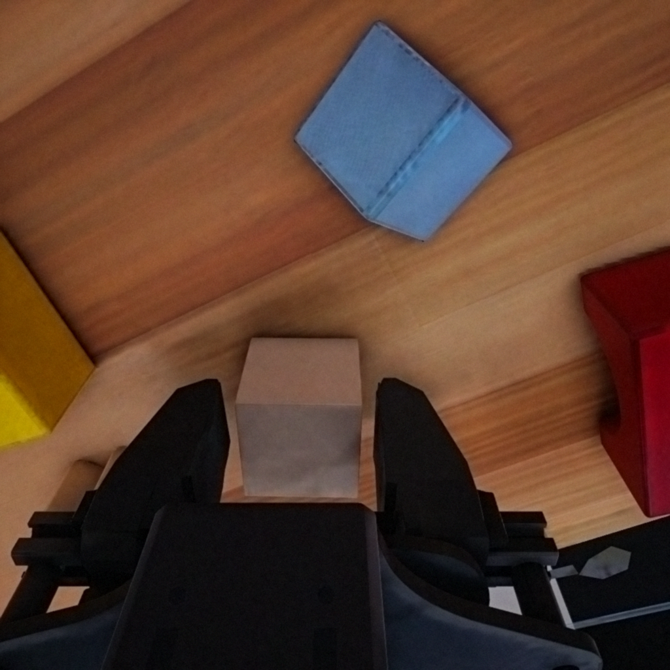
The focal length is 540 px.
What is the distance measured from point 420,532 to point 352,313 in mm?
65

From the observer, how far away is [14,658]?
8.4cm

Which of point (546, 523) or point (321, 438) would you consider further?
point (321, 438)

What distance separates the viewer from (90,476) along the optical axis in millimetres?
168

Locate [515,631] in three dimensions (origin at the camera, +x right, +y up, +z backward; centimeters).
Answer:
(2.7, -4.4, -8.1)

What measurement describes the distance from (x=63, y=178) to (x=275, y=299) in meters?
0.06

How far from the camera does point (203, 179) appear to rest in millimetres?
127

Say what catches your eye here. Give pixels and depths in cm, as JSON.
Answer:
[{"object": "blue triangular block", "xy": [392, 126], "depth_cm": 10.7}, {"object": "wooden block", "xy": [302, 412], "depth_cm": 12.4}]

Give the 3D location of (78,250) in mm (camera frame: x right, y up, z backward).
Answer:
(-64, 21, -136)

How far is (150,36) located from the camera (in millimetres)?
112

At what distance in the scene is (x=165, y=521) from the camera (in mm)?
68

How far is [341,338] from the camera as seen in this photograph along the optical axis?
14.8 cm

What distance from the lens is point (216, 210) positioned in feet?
0.43

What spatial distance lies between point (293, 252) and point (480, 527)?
0.08 metres

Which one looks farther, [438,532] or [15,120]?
[15,120]

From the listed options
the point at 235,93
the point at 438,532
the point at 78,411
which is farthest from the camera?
the point at 78,411

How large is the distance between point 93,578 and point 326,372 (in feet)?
0.21

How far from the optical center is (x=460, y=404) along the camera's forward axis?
0.16 metres
